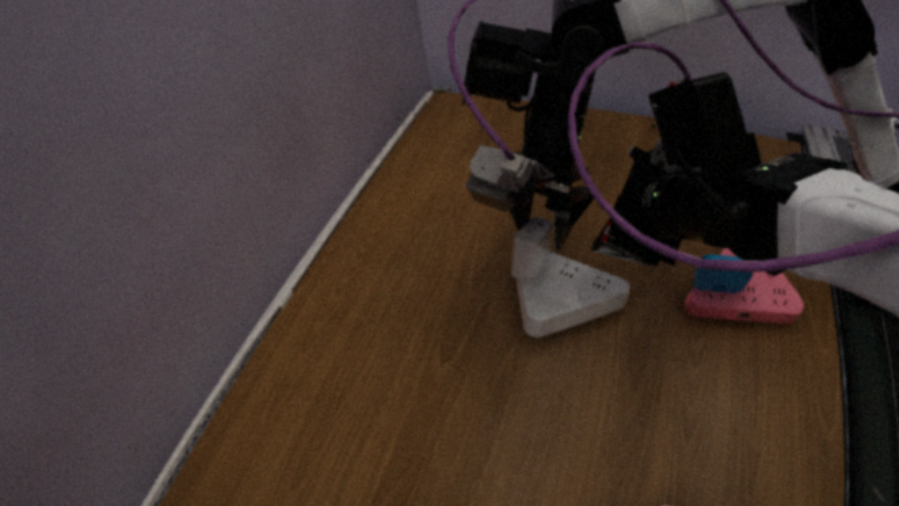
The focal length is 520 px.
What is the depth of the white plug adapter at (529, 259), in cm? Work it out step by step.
Physical span ~ 7.5 cm
Endpoints: (527, 282), (535, 217)
Apparent span = sqrt((535 - 527)**2 + (282 - 217)**2) = 65 px
Depth = focal length * physical span / apparent span = 520 * 7.5 / 65 = 60.0 cm
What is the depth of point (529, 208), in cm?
60.0
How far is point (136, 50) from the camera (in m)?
0.401
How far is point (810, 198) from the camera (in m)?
0.243
